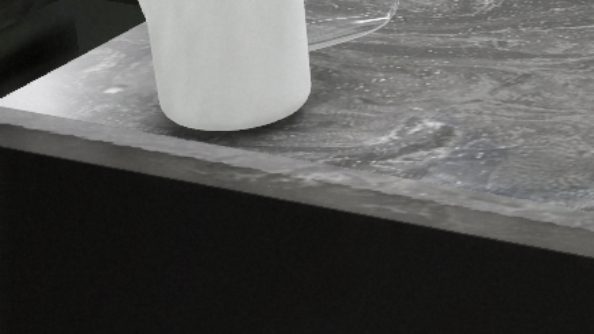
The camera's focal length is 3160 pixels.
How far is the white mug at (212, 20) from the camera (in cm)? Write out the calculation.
Actual size ≈ 7.5 cm
Opposite edges: (148, 26), (304, 12)
Size in the image = √((304 - 148)² + (26 - 12)²) = 157 px
Depth = focal length · actual size / size in the image = 3160 · 7.5 / 157 = 151.0 cm
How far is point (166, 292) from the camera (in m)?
1.22
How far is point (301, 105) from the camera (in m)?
1.53
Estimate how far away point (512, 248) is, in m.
1.12
